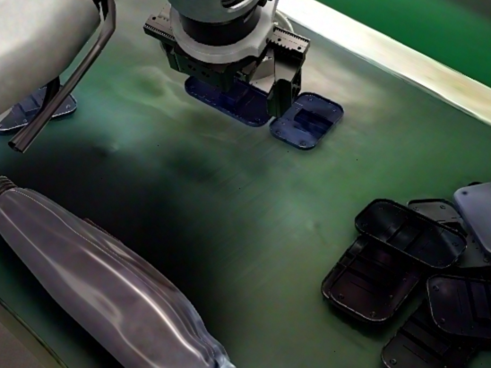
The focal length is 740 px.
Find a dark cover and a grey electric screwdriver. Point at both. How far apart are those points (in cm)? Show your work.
Dark cover: pixel (383, 280), depth ≈ 46.1 cm
Grey electric screwdriver: pixel (31, 227), depth ≈ 42.8 cm
Gap across the image ≈ 21.5 cm
Depth gap = 46.1 - 42.8 = 3.3 cm
Distance = √(gap across the image² + depth gap²) = √(21.5² + 3.3²) = 21.8 cm
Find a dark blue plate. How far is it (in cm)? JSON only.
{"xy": [310, 107], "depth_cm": 60.3}
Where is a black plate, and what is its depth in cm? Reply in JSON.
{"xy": [464, 295], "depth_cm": 45.8}
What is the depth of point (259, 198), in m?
0.521
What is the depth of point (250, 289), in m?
0.459
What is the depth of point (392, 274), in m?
0.461
